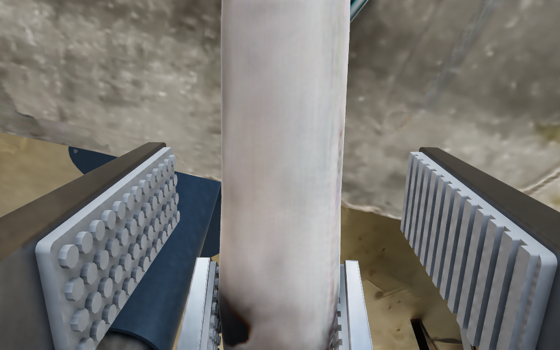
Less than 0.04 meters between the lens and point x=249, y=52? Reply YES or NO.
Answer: NO
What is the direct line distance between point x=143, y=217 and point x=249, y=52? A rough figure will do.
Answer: roughly 0.04 meters
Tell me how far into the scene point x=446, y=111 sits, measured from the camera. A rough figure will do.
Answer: roughly 0.18 meters
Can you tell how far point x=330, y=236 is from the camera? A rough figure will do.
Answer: roughly 0.11 meters
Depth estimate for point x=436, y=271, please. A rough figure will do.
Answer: roughly 0.08 meters
